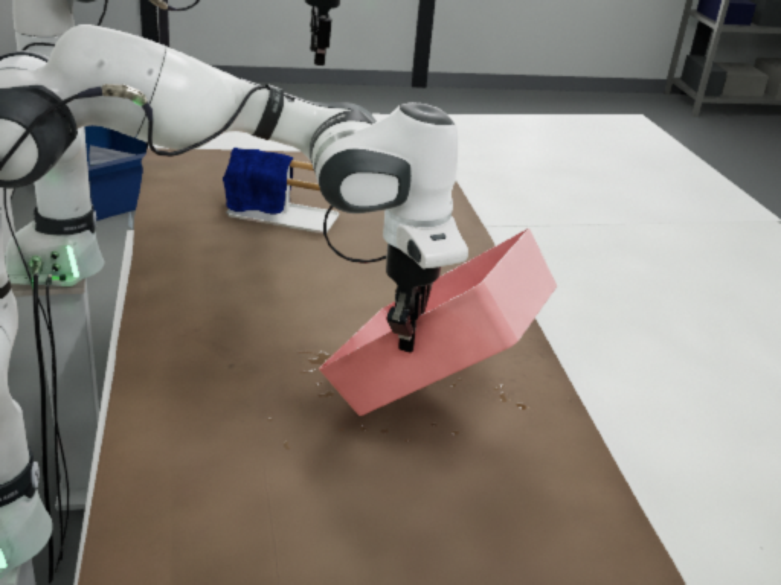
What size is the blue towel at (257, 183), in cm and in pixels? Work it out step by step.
Physical size: about 13.7 cm
Opposite edges: (255, 210), (260, 149)
Size in the image = sqrt((260 - 255)^2 + (210 - 149)^2) = 61 px
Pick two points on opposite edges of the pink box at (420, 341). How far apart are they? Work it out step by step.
Physical size: about 37.3 cm
Opposite edges: (335, 388), (550, 270)
Size in the image = sqrt((550 - 335)^2 + (388 - 270)^2) = 245 px
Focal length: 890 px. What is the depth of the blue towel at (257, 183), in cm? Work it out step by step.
Depth = focal length * physical size / size in the image = 890 * 13.7 / 61 = 199.9 cm
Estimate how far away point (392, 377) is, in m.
1.310
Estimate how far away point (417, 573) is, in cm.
118.5
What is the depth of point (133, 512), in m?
1.237
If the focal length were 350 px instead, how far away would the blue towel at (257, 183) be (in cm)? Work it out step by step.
Depth = focal length * physical size / size in the image = 350 * 13.7 / 61 = 78.6 cm
